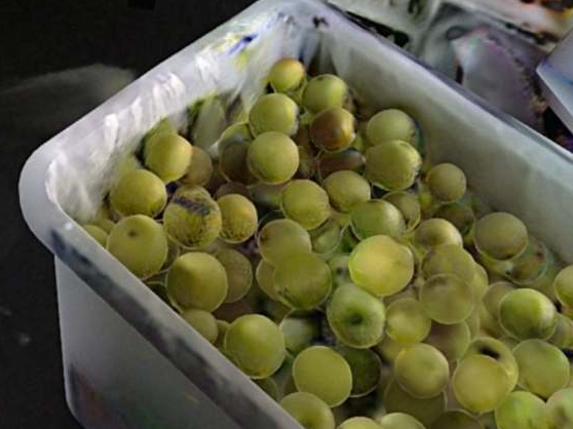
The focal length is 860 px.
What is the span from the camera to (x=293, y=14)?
602mm

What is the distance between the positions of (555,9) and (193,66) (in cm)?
29.3

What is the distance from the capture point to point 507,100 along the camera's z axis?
2.397 ft

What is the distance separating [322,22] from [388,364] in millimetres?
242

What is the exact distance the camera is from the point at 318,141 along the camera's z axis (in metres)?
0.573

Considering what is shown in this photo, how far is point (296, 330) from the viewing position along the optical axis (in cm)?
48.8

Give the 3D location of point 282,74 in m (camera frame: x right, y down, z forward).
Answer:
(-0.003, -0.096, 0.588)

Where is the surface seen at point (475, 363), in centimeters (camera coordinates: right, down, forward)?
(10.1, 8.1, 48.6)

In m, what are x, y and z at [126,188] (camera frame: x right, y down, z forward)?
(-0.097, -0.016, 0.514)

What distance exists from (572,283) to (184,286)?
24.6 cm

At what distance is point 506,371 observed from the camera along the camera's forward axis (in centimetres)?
50.4

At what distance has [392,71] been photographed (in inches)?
23.50

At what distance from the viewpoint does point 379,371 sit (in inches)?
19.57

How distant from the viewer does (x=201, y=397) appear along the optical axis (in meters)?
0.443

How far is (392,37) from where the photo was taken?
71.7 cm
